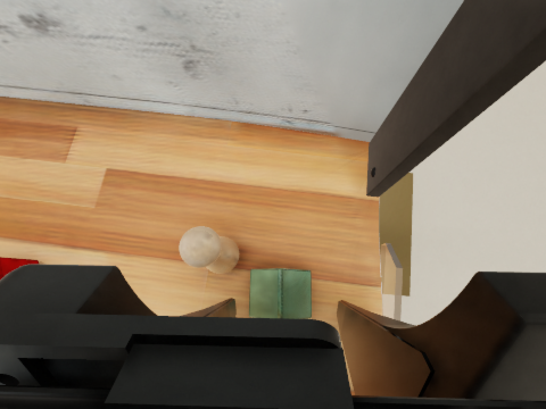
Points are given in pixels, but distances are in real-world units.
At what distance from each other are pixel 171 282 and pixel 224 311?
0.070 m

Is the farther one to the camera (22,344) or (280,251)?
(280,251)

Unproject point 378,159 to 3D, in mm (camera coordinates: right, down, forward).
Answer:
(68, -29, 179)

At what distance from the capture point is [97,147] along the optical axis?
21.1 cm

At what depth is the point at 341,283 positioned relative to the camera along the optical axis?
0.595 ft

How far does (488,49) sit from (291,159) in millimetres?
133

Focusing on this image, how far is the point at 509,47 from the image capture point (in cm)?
7.4

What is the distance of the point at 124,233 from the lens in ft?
0.635

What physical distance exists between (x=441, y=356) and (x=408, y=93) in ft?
0.407

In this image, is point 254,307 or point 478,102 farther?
point 254,307

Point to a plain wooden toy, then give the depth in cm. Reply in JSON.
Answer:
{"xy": [207, 245], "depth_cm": 13.1}

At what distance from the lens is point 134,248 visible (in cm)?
19.1

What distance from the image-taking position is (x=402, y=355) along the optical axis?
0.253 ft

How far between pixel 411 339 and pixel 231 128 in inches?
7.10

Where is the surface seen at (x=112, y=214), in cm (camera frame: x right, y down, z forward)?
(-11.3, 0.7, 19.7)

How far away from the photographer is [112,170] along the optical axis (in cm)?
20.6

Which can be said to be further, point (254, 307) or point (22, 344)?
point (254, 307)

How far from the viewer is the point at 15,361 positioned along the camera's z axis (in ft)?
0.130
